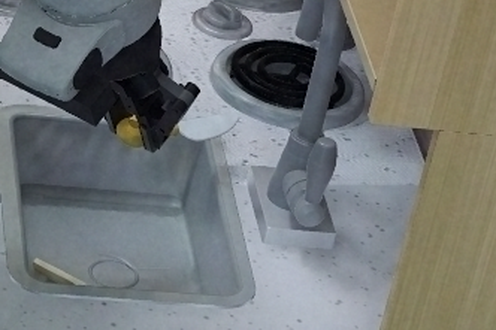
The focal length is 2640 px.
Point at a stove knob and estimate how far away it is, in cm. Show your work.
Location: (220, 17)
Endpoints: (206, 7), (241, 25)
Apparent span = sqrt((241 - 206)^2 + (25 - 7)^2) = 39 px
Physical span ≈ 3.6 cm
Depth = focal length * physical span / apparent span = 2640 * 3.6 / 39 = 243.7 cm
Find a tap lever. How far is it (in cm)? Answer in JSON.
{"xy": [321, 178], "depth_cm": 201.8}
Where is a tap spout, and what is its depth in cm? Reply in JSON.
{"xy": [324, 75], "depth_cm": 203.4}
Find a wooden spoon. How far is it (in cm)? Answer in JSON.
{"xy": [64, 278], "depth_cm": 205.5}
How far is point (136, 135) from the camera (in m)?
2.04
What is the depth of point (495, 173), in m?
1.87
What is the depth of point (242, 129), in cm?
220.0
